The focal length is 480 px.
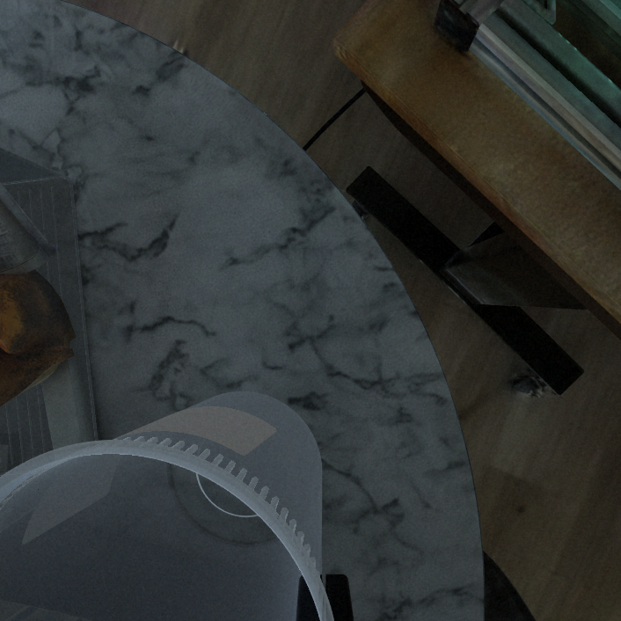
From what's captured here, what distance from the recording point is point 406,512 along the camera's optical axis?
15.39 inches

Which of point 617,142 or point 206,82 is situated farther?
point 206,82

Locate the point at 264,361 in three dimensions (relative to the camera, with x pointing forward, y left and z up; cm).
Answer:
(39.8, 3.8, -4.2)

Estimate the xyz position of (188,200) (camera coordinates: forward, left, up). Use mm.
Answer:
(400, 102, 92)

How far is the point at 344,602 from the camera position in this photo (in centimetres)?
13.5

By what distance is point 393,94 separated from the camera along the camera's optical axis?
413 millimetres

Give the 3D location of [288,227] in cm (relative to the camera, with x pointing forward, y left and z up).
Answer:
(39.4, 1.8, 6.8)

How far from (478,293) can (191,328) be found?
0.613 m

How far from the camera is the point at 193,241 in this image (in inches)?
15.78

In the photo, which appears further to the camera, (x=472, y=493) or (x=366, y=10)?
(x=366, y=10)

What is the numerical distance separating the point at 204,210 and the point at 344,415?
205 millimetres

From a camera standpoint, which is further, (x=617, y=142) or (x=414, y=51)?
(x=414, y=51)

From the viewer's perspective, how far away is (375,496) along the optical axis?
39.3cm

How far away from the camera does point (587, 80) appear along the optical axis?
0.361 metres

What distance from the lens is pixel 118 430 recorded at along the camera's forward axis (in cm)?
40.9

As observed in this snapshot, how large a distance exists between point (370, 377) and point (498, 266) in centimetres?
33.3

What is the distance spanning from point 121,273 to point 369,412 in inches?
9.34

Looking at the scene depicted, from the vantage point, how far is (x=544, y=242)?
0.416 meters

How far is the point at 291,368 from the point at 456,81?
282 millimetres

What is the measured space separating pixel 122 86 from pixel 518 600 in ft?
2.000

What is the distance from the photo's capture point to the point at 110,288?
1.336 feet
